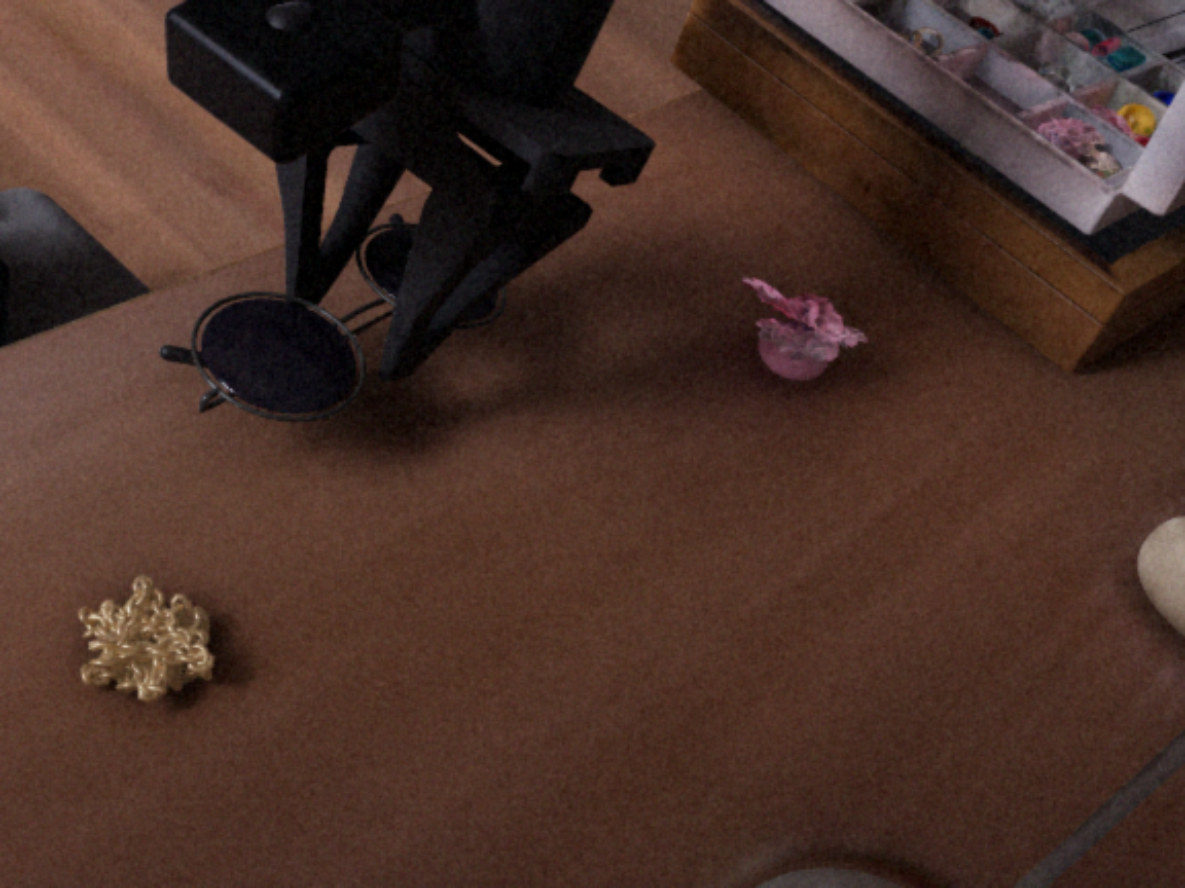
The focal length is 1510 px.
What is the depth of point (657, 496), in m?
0.502
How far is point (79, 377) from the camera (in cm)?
46.2
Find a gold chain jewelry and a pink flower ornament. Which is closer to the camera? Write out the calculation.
Gold chain jewelry: pixel (145, 634), depth ≈ 39.3 cm
Pink flower ornament: pixel (803, 350), depth ≈ 54.9 cm
Comparison: 39.3 < 54.9
Answer: gold chain jewelry
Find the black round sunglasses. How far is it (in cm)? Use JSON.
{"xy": [254, 346], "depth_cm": 44.9}
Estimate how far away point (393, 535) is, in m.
0.454
